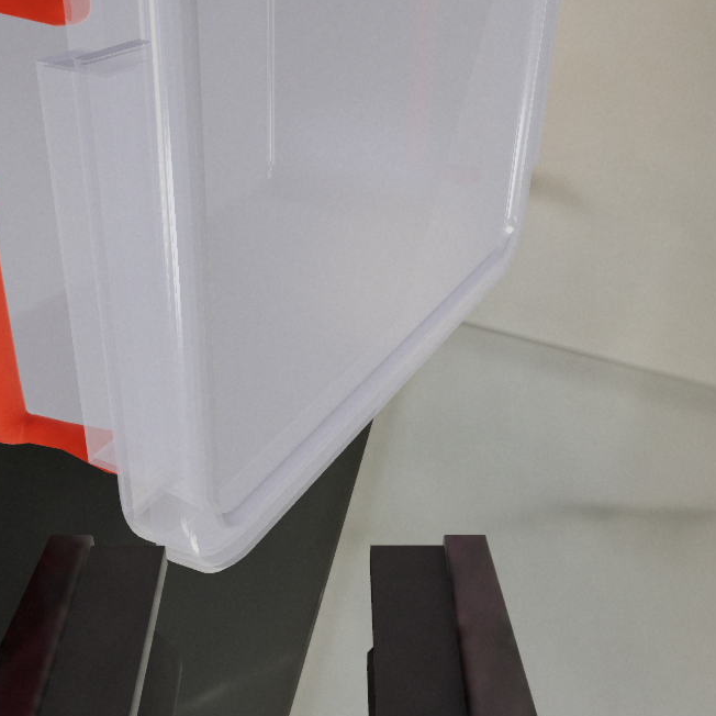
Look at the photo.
Q: Would you say point 158,663 is behind point 420,466, depth-wise, from the camera's view? (Y/N)
A: N
Q: Estimate how far from the lens point 33,10 is. (in mm) Leave out the unit.
A: 140
Q: what's the gap in depth from point 493,597 to point 532,208
(in mm) Leave out the unit.
A: 419
Q: What's the straight distance from point 532,208 over to point 420,466? (in mm) Leave out the unit.
A: 152
Q: Give the 3D distance separating point 689,67 and point 158,663. (in mm) Leave out the unit.
A: 464
Q: i need the depth for point 689,67
(in mm) Leave out the unit.
A: 483
